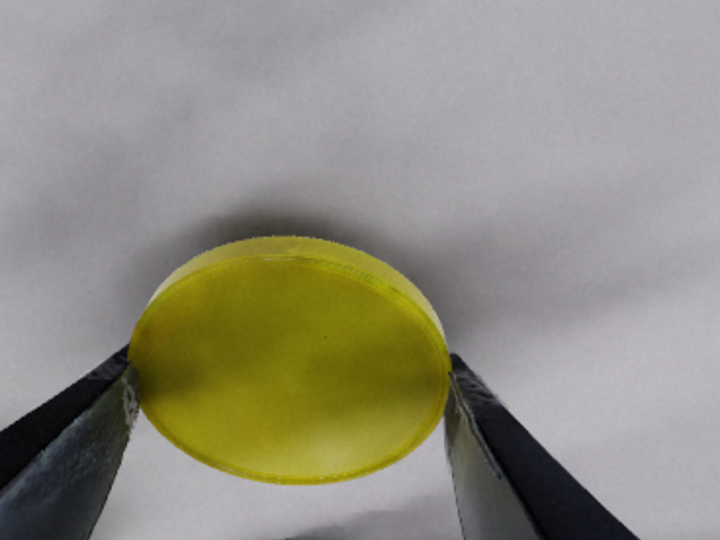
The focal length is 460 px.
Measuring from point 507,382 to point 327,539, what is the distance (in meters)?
0.11

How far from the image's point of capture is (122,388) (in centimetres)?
9.3

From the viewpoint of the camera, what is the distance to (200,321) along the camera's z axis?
93 mm

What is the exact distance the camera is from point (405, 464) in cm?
16.5

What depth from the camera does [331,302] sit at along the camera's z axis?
0.09 meters

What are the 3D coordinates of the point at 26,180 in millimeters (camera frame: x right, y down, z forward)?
(-77, -21, 101)

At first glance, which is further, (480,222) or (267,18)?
(480,222)

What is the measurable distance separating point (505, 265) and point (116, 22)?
0.330ft

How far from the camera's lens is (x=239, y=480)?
0.17 metres

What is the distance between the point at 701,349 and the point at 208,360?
5.20 inches

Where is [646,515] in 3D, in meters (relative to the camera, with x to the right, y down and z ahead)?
(0.106, 0.089, 0.184)

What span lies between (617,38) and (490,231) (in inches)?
1.84

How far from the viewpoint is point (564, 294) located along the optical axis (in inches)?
4.81

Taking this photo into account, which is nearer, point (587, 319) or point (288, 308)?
point (288, 308)

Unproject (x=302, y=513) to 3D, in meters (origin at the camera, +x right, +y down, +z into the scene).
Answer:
(-0.022, 0.090, 0.182)

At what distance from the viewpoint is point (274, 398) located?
0.346 ft

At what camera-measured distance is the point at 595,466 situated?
166 millimetres

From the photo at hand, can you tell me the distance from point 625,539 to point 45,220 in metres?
0.13

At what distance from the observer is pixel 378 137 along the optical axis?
3.80 inches

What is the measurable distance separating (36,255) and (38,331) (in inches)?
1.06
